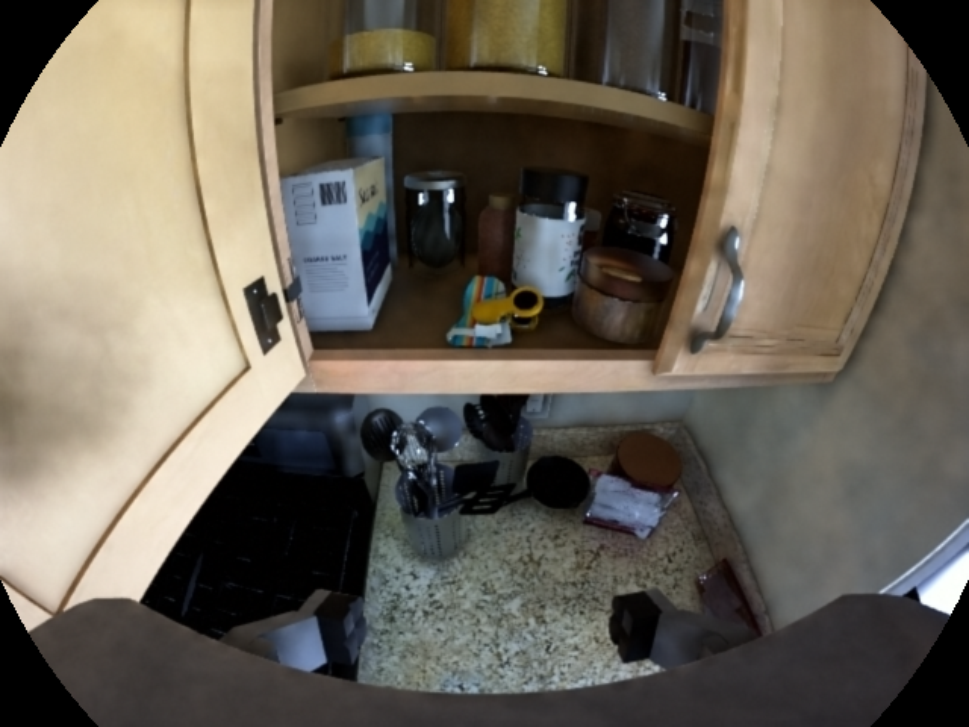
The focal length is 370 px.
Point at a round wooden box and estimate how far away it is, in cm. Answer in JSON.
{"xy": [603, 294], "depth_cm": 34.9}
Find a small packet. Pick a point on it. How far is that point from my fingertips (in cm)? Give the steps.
Where the fingertips would meet: pixel (488, 619), depth ≈ 9.4 cm
Small packet: pixel (498, 315), depth ≈ 35.6 cm
Forward = object depth − fingertip depth = 35.6 − 9.4 = 26.2 cm
Right of the fingertips ≈ 1.3 cm
Down from the fingertips ≈ -12.6 cm
Total distance = √(forward² + right² + down²) = √(26.2² + 1.3² + (-12.6)²) = 29.1 cm
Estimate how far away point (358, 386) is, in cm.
34.2
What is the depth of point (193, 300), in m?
0.18
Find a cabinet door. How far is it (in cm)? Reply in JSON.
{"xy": [821, 229], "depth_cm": 23.9}
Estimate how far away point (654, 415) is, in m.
0.84
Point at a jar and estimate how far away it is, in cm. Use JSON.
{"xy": [533, 256], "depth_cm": 36.8}
